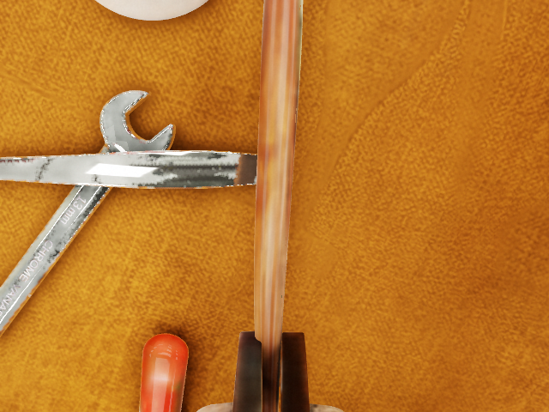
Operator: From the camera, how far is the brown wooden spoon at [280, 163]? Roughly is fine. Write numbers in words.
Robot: five inches
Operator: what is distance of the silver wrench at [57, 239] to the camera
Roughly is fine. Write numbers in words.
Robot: seven inches
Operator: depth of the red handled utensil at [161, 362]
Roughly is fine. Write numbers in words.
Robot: six inches
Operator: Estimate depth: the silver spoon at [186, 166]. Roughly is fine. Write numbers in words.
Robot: six inches
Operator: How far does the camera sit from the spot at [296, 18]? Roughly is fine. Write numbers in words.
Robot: five inches
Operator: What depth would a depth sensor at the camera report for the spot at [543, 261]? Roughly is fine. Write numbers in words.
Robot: seven inches
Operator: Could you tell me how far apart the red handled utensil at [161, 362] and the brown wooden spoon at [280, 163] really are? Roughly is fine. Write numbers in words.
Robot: four inches
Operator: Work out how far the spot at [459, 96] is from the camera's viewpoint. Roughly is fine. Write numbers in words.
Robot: six inches
